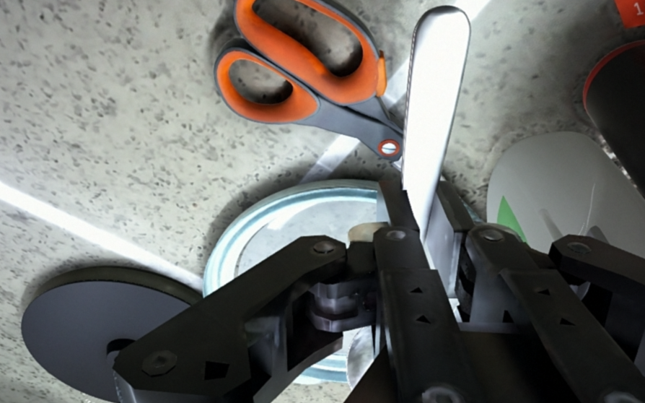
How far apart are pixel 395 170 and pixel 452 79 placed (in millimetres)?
153

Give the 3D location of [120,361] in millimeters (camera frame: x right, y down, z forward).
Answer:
(-34, 27, 84)

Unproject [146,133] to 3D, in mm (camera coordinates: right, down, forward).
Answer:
(-96, -37, 273)

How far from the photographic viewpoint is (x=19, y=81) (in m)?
0.256

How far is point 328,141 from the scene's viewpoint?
0.896 ft

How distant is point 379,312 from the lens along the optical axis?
0.336 feet

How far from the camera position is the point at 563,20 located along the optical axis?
0.753ft

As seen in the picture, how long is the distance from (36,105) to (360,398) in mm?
255

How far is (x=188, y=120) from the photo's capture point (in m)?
0.267

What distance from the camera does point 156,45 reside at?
24.2 cm

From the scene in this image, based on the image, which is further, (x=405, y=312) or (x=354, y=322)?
(x=354, y=322)

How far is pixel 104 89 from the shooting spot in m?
0.258

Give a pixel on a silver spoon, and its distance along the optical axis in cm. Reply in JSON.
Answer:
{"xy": [425, 107], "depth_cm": 13.7}

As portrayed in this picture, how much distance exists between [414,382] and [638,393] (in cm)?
3.2

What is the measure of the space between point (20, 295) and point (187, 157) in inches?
7.29

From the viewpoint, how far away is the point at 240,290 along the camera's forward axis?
0.103 m

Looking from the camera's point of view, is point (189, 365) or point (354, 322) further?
point (354, 322)

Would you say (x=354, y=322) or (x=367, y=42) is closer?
(x=354, y=322)
